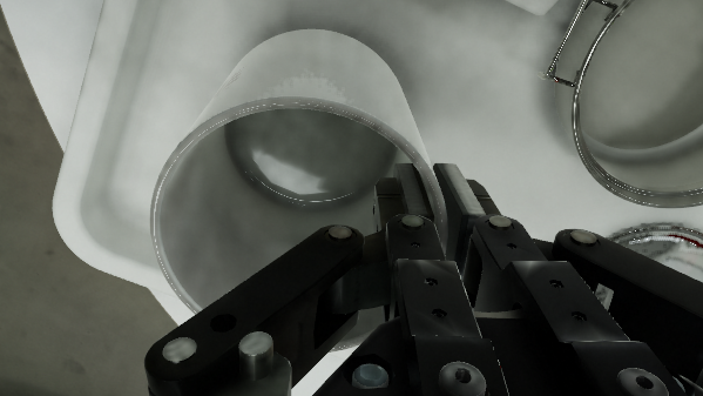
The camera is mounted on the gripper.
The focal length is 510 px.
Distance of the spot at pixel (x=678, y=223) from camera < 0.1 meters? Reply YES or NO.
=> NO.
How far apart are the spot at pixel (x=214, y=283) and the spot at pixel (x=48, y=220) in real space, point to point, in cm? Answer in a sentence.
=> Going straight from the spot at pixel (x=214, y=283) to the spot at pixel (x=48, y=220) covers 111.9 centimeters.
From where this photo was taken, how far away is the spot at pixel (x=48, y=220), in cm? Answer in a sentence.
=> Along the camera's viewing axis, the spot at pixel (x=48, y=220) is 109.1 centimeters out.
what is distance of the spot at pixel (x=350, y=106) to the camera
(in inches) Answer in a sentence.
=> The spot at pixel (x=350, y=106) has a depth from the camera of 4.8 inches.
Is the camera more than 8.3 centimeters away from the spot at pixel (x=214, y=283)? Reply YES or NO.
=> YES.
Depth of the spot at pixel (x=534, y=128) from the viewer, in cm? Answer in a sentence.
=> The spot at pixel (x=534, y=128) is at a depth of 24.4 centimeters.
